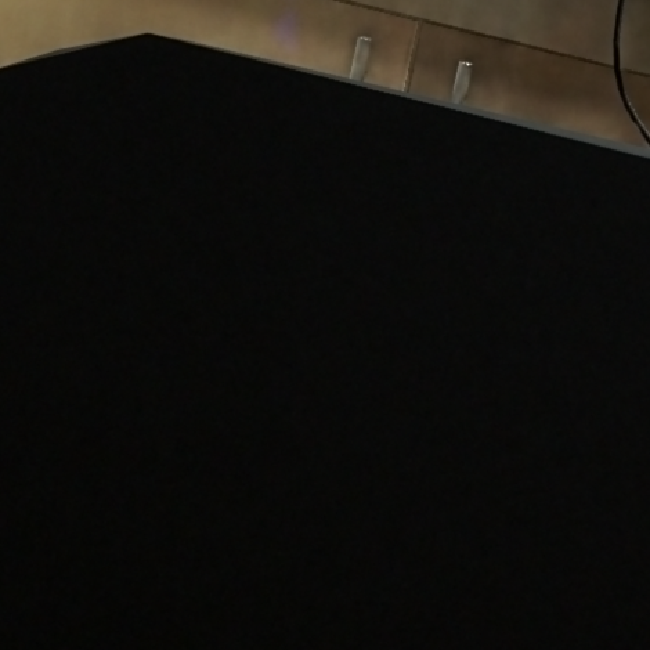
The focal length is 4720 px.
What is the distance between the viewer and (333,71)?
4042 mm

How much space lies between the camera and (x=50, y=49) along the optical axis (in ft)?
13.416

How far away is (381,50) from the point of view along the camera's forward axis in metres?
4.030

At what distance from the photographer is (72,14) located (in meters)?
4.079
